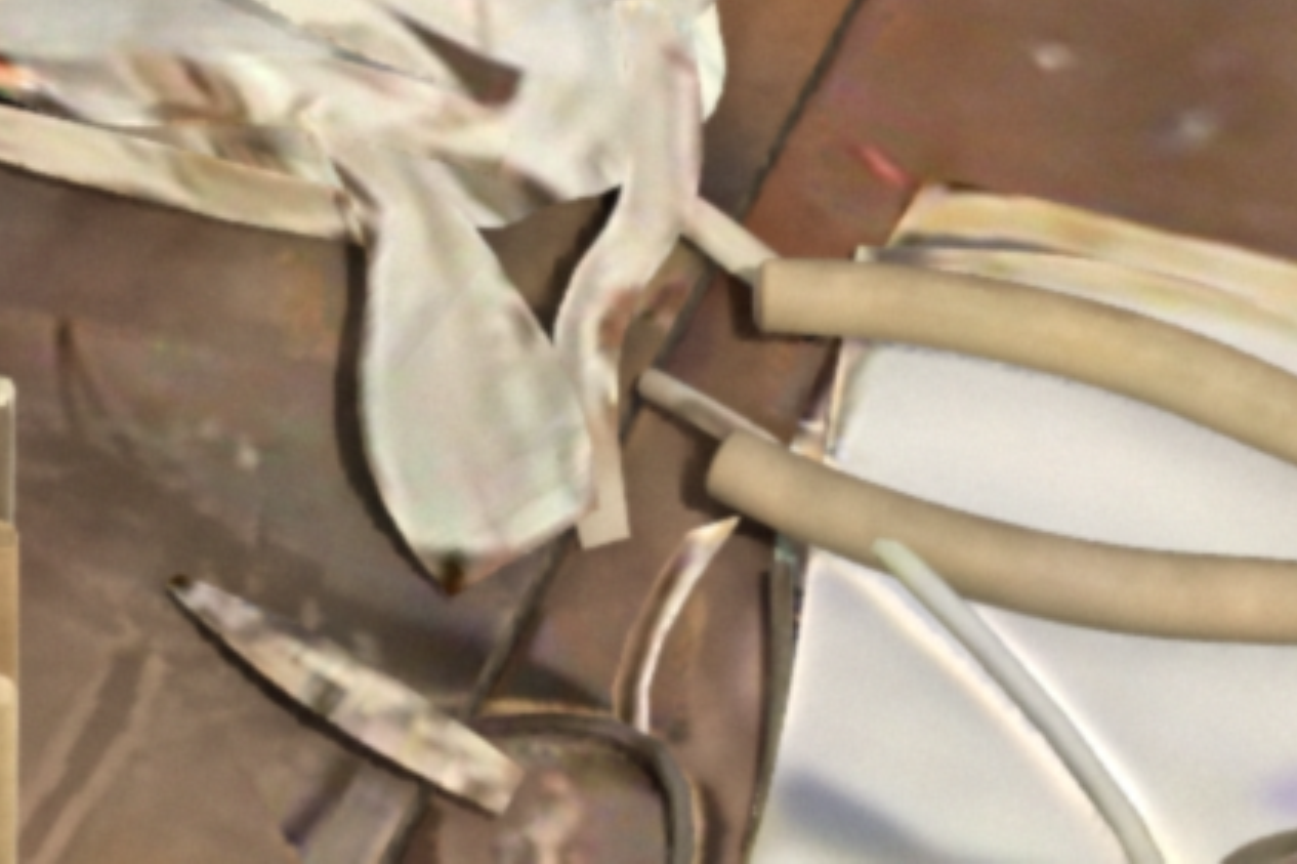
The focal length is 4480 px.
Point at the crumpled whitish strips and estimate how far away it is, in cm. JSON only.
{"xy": [272, 23], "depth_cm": 75.9}
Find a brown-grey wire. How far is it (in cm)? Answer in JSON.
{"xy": [517, 721], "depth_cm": 69.5}
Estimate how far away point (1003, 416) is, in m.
0.733
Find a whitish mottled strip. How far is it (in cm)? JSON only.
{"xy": [404, 733], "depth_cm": 68.4}
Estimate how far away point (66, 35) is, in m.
0.758
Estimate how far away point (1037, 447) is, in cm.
72.9
